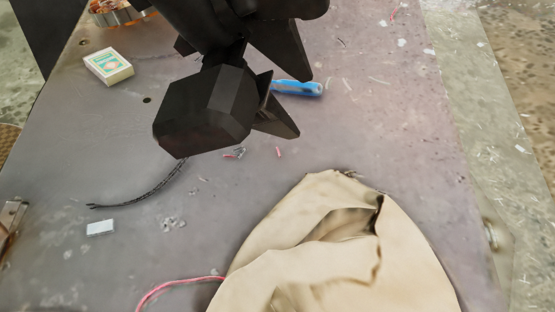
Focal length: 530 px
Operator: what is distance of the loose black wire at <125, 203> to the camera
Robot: ~18.7 inches
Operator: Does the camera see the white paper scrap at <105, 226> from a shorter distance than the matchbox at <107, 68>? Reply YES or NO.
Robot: YES
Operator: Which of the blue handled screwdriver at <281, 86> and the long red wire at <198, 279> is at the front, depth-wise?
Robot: the long red wire
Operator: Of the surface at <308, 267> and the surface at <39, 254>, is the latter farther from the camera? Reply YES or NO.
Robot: YES
